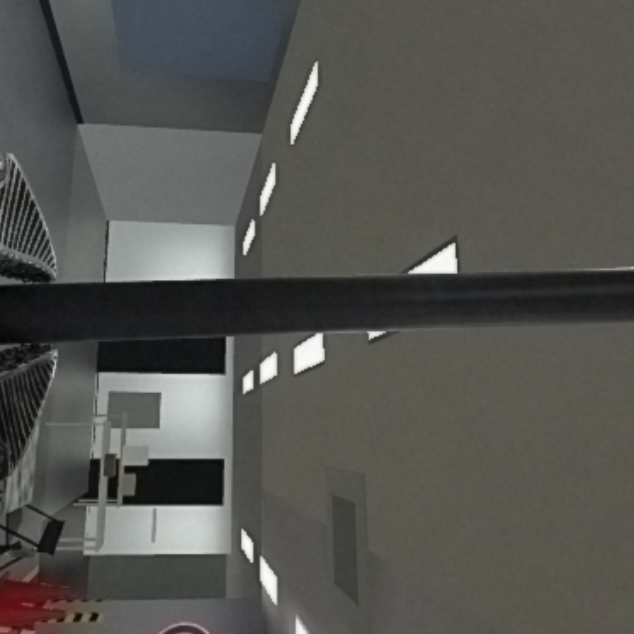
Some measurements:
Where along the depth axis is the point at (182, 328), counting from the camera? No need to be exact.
18 centimetres
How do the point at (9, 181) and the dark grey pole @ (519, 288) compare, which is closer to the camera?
The point at (9, 181)
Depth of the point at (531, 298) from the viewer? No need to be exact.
20 centimetres
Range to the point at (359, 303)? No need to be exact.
19 centimetres
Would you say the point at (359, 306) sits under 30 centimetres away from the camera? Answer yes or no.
Yes
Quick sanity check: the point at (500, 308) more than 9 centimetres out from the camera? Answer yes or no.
Yes
